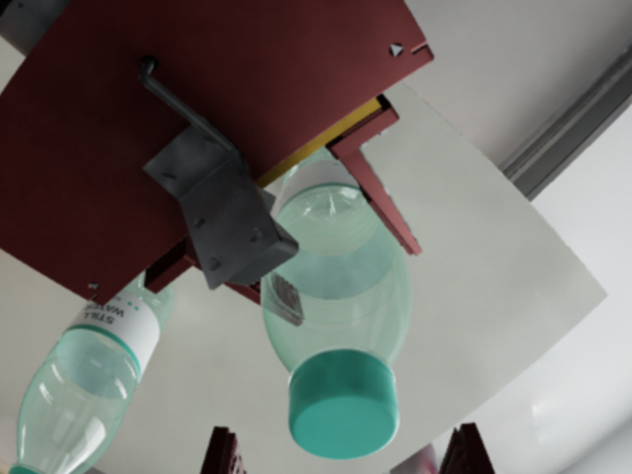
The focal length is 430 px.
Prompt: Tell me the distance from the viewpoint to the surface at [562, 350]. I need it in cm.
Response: 136.8 cm

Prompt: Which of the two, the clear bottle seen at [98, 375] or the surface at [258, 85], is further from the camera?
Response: the clear bottle seen at [98, 375]

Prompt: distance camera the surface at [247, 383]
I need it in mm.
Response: 398 mm

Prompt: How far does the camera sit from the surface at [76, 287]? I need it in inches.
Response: 6.1 in

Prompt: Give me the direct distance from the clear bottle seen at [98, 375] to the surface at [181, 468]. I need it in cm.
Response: 32.9 cm

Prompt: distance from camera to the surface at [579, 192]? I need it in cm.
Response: 110.6 cm

